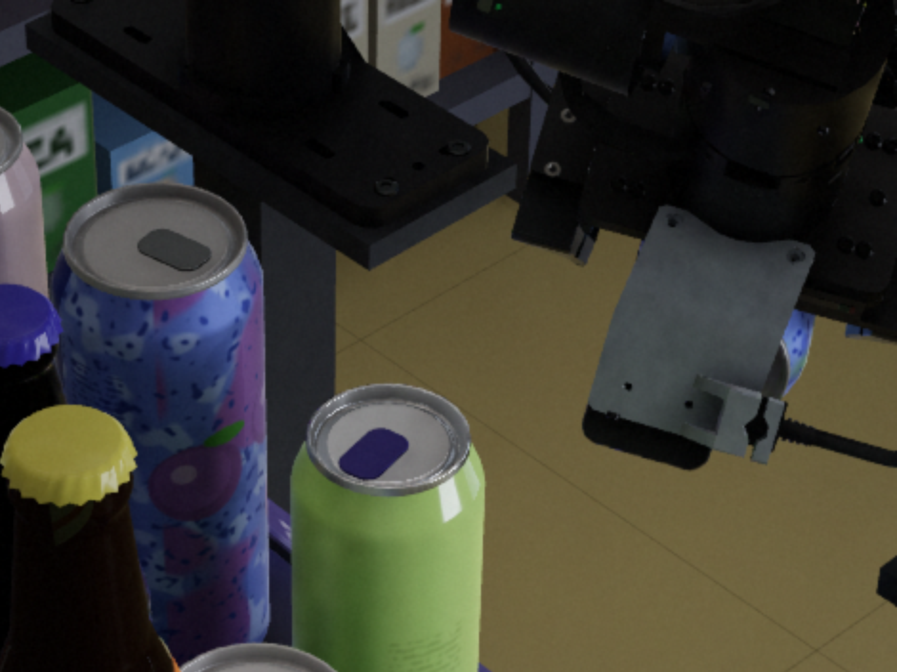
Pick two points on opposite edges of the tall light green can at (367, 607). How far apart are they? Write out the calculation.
True size ~ 5.7 cm
Opposite edges: (292, 607), (480, 607)
Size in the image = 480 - 292 = 188 px
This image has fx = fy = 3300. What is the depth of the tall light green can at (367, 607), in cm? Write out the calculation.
Depth = focal length * true size / size in the image = 3300 * 5.7 / 188 = 100.1 cm
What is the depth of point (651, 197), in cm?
106.3
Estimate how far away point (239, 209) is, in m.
1.36
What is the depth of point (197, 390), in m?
1.01
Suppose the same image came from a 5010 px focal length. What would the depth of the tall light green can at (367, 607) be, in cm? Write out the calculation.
Depth = focal length * true size / size in the image = 5010 * 5.7 / 188 = 151.9 cm
